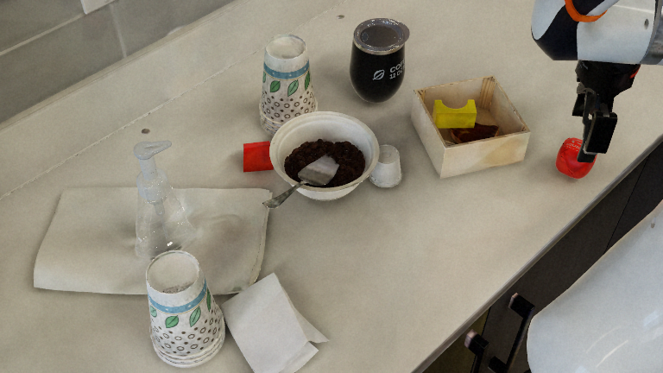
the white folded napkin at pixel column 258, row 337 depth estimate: 0.90 m
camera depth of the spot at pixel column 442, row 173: 1.10 m
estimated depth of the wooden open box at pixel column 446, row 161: 1.08 m
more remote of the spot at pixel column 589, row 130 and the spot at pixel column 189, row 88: The spot at pixel column 189, row 88
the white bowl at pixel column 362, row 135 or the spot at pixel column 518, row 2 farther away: The spot at pixel column 518, row 2
